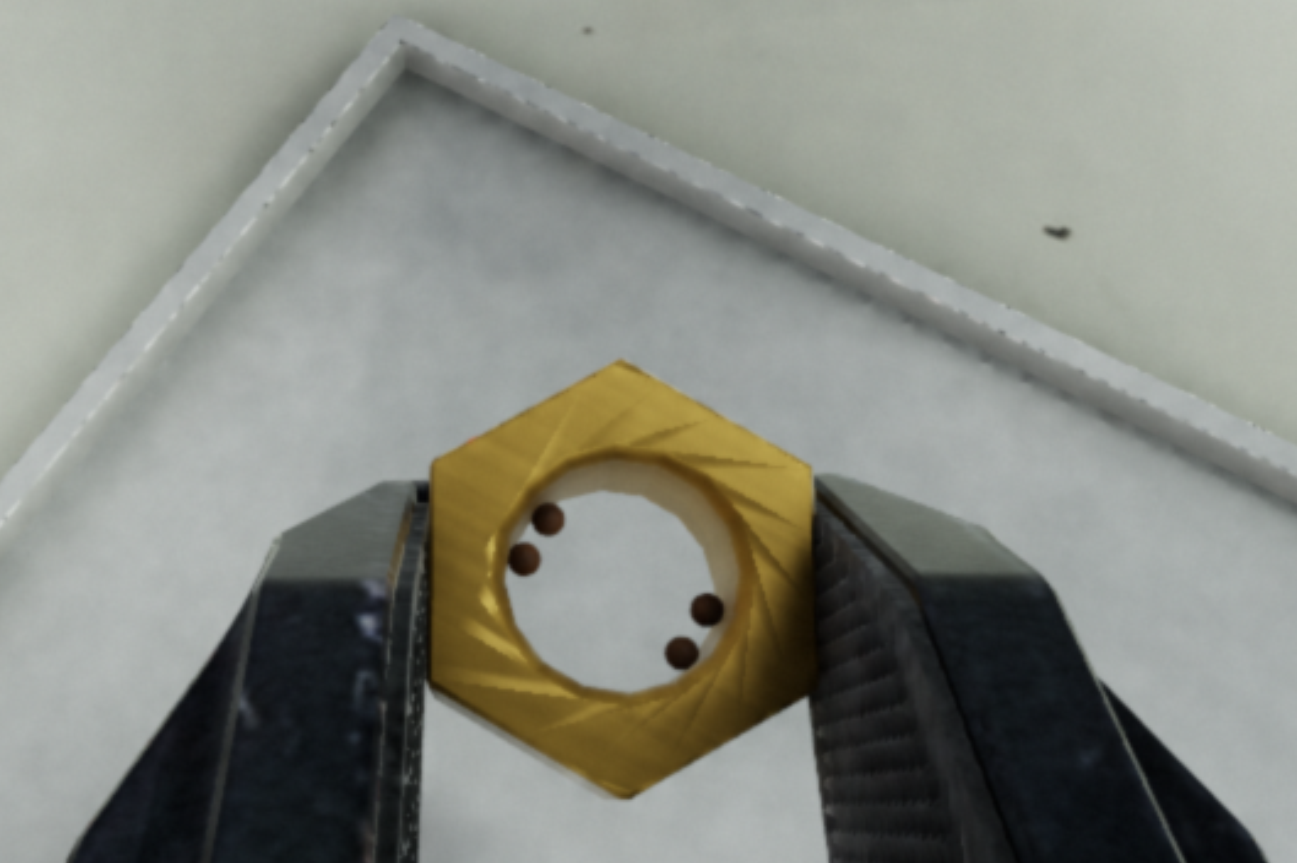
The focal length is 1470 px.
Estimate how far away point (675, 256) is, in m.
0.20
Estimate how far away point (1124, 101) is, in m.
0.21
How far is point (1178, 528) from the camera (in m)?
0.18
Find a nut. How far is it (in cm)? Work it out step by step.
Pixel: (560, 432)
Opposite edges: (429, 684), (813, 475)
Apparent span = sqrt((813 - 429)**2 + (684 - 475)**2) = 437 px
True span ~ 2.9 cm
Depth = focal length * true span / apparent span = 1470 * 2.9 / 437 = 9.8 cm
